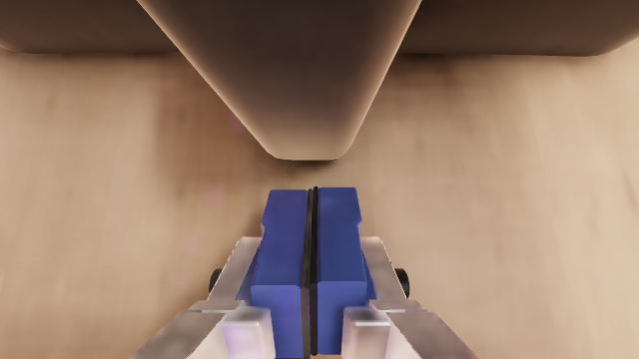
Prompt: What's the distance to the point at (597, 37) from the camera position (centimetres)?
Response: 10.4 cm

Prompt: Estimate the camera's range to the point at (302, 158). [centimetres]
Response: 9.5 cm

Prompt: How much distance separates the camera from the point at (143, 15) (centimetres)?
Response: 9.4 cm

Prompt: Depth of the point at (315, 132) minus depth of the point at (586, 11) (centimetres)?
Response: -2.6 cm

